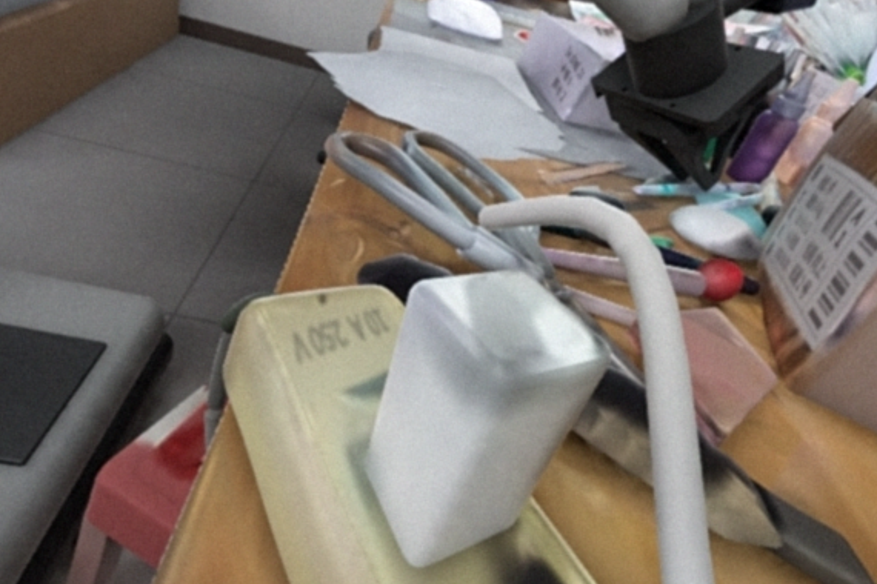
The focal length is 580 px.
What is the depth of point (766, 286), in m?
0.328
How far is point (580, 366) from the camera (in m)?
0.102
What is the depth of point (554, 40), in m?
0.561
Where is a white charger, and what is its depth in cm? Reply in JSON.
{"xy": [434, 441], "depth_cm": 10.8}
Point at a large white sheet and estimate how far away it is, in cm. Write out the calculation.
Pixel: (476, 120)
Edges: (340, 53), (559, 149)
Size in pixels = √((559 − 340)² + (149 − 53)²) = 239 px
Physical size ≈ 19.8 cm
Depth = focal length × physical size / size in pixels = 580 × 19.8 / 239 = 48.1 cm
